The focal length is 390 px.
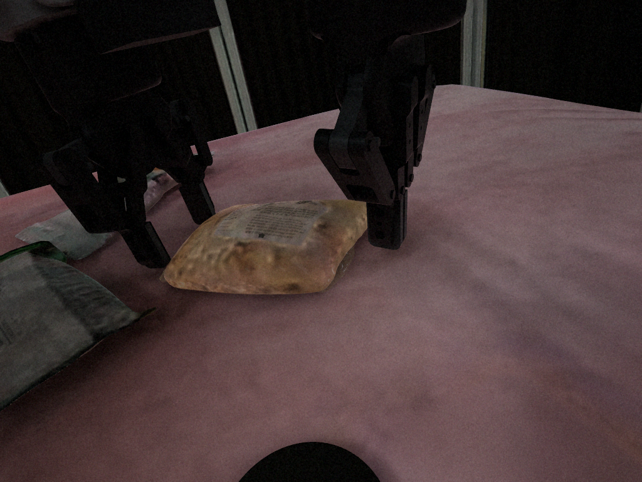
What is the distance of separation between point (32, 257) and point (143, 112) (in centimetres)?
14.2

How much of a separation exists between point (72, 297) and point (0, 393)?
62mm

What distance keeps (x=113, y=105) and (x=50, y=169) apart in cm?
6.0

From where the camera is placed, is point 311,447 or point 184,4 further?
point 184,4

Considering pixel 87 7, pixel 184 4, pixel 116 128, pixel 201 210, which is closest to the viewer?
pixel 87 7

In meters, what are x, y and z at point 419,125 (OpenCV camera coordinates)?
(0.055, -0.065, 0.218)

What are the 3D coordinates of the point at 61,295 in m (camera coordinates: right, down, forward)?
(-0.161, 0.034, 0.243)

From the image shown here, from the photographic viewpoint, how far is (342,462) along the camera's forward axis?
0.468ft

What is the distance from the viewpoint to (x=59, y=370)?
8.02 inches

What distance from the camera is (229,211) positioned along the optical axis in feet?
0.99

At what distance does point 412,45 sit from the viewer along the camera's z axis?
201 mm

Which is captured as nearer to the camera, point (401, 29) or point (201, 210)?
point (401, 29)

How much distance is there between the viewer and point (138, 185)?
27.2cm

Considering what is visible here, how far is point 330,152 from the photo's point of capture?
17.3cm

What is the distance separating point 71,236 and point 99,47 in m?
0.24

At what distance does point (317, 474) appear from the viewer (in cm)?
14.1

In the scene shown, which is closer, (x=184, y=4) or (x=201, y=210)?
(x=184, y=4)

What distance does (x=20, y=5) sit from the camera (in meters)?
0.21

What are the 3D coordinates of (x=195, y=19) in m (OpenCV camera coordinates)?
(-0.079, -0.140, 0.246)

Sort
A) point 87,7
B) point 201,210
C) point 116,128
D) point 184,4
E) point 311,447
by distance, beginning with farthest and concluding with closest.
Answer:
point 201,210, point 116,128, point 184,4, point 87,7, point 311,447

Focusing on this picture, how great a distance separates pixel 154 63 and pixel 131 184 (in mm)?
85

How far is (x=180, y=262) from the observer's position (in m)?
0.28

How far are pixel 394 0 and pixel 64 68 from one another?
199 millimetres
